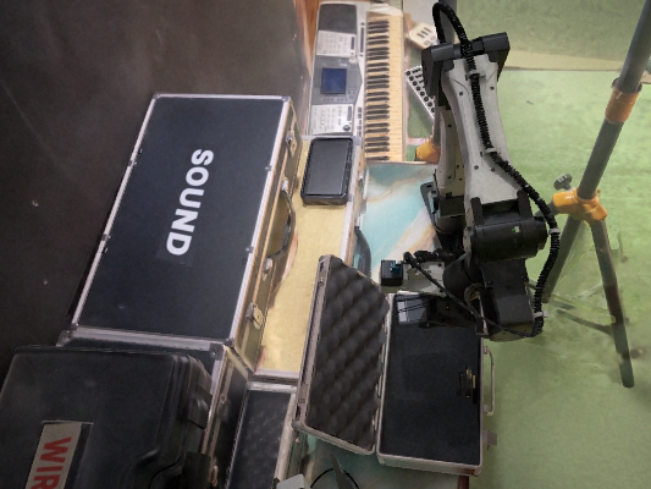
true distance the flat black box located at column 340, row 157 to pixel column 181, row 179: 0.30 metres
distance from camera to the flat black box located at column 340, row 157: 1.10 metres
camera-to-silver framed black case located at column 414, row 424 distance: 0.93 metres
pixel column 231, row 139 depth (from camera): 1.02 metres
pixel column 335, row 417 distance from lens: 0.82 metres
